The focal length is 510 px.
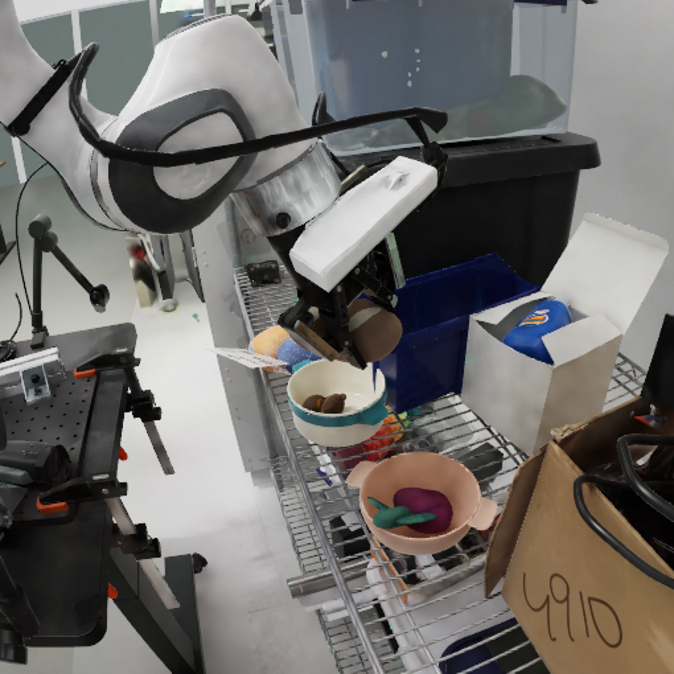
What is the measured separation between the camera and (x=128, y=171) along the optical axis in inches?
11.40

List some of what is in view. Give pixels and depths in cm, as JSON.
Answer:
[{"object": "white open box", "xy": [516, 403], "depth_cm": 57.1}]

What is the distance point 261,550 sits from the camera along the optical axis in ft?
4.360

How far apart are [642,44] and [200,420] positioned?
1.875 m

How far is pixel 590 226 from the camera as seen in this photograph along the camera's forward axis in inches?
24.27

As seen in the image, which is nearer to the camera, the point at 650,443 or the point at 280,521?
the point at 650,443

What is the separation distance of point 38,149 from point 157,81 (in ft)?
0.429

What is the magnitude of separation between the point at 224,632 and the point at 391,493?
34.06 inches

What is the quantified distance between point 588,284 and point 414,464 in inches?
12.52

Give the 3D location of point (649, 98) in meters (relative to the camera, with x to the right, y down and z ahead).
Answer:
(0.827, -0.607, 1.060)

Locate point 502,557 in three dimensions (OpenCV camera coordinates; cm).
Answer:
(14.3, 19.9, 41.1)

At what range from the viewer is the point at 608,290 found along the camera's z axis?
0.577 metres

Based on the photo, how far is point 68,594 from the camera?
0.405 metres

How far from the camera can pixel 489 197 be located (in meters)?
0.763

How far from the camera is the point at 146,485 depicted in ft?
5.078

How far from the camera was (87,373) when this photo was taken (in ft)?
2.280

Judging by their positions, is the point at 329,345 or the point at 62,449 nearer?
the point at 329,345
